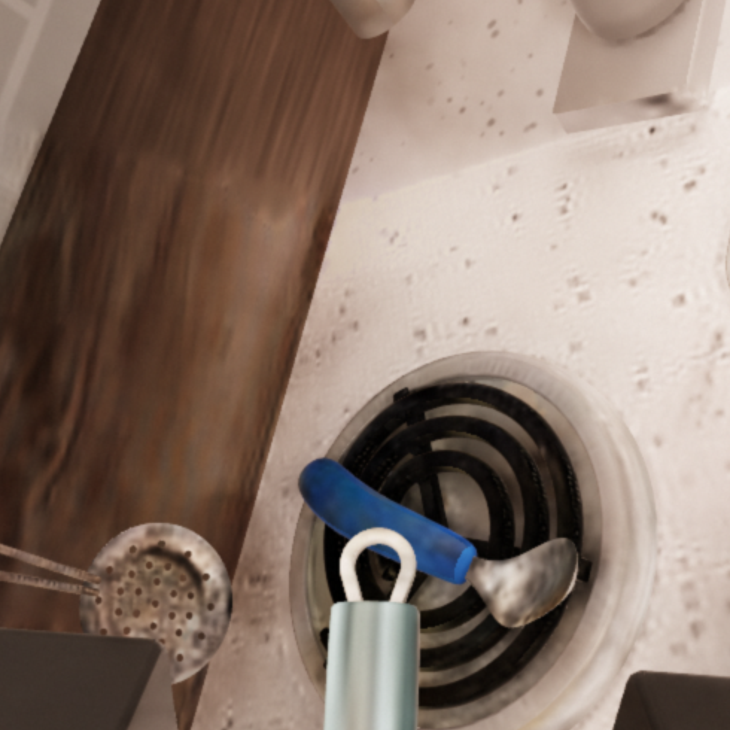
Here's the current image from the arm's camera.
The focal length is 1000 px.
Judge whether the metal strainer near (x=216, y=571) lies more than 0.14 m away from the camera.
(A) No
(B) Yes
B

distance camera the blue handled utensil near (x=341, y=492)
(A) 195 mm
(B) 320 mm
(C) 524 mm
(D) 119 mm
B

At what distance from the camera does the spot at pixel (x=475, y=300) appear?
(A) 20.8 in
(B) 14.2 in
B

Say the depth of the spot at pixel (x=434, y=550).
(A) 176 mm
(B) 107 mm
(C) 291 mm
C

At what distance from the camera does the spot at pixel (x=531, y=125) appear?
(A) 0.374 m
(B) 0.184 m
A

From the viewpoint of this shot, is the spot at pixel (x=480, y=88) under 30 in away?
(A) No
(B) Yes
B

